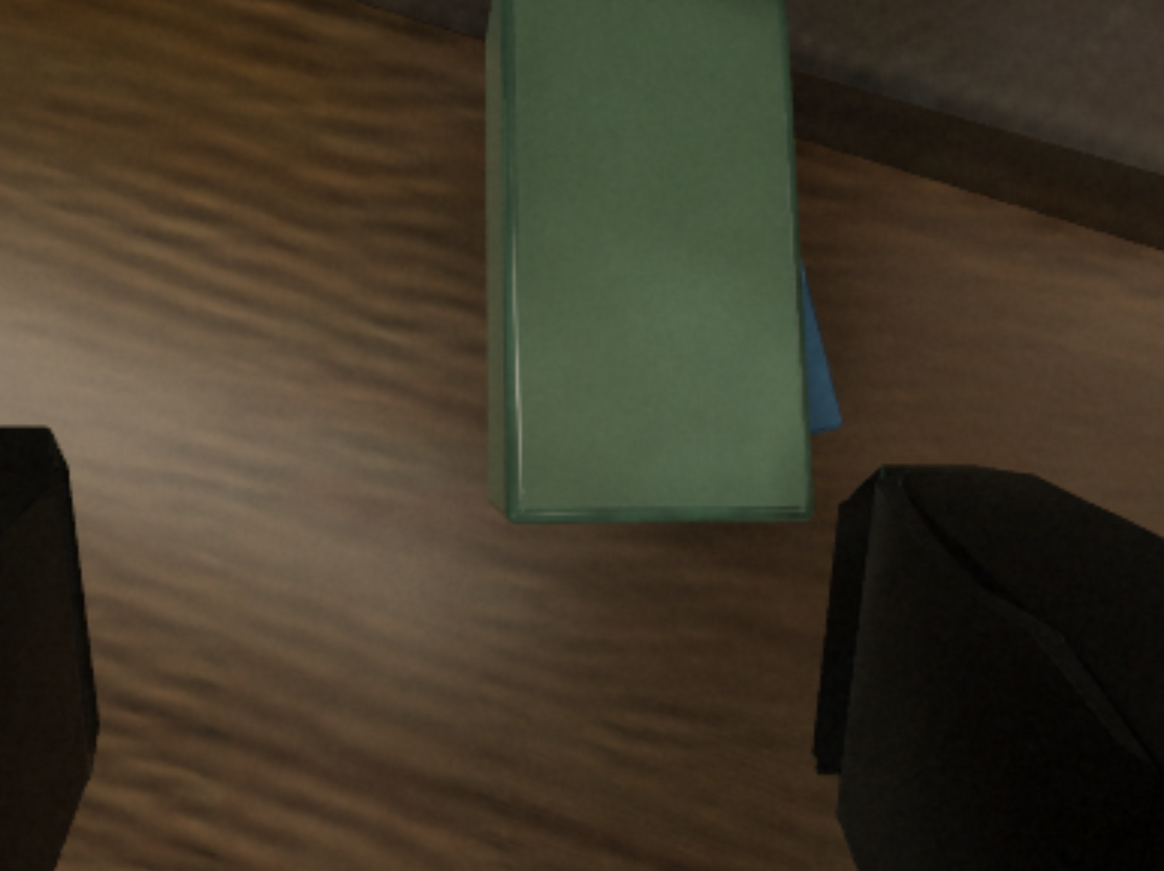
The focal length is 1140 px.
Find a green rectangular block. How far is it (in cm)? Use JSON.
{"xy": [619, 200], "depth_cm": 11.5}
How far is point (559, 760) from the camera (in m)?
0.16
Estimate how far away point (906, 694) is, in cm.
6.4
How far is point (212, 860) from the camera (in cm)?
16.1
